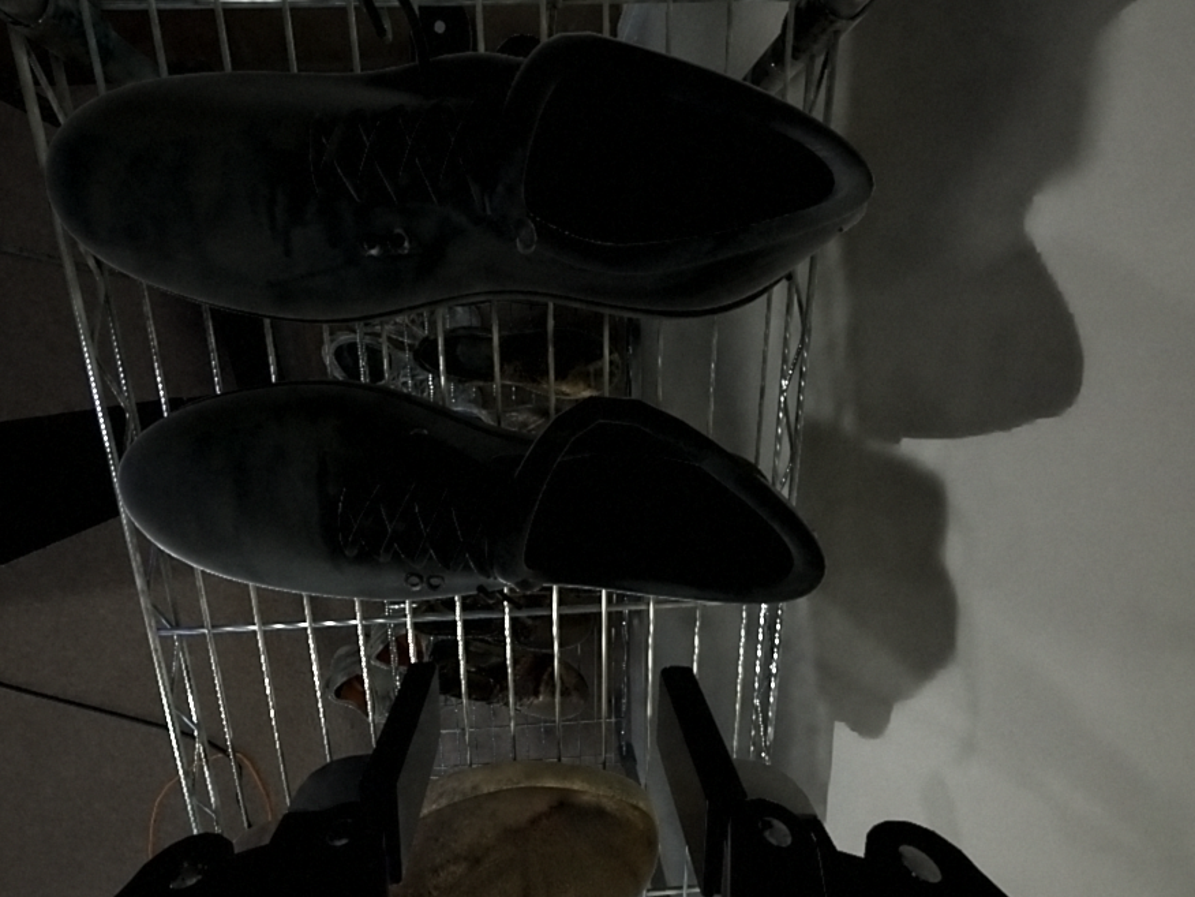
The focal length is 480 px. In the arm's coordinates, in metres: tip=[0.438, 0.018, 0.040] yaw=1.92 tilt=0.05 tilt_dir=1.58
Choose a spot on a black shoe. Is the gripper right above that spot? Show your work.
Black shoe: pixel (381, 180)
Going straight down, the gripper lands at: (533, 516)
Gap right in the image ~ -0.052 m
Gap up in the image ~ 0.138 m
Image right, in the arm's axes = (cos(yaw), sin(yaw)) = (cos(1.92), sin(1.92)) = (-0.342, 0.940)
Image up, in the arm's axes = (-sin(yaw), cos(yaw)) = (-0.940, -0.342)
Move = gap right * image right + gap up * image up = -0.052 * (-0.342, 0.940) + 0.138 * (-0.940, -0.342) = (-0.112, -0.096) m
Goal = tip + move = (0.438, 0.018) + (-0.112, -0.096) = (0.326, -0.078) m
Length of the move = sqrt((-0.112)**2 + (-0.096)**2) = 0.148 m
Lined up (within 0.02 m)? 0.148 >= 0.02, so no
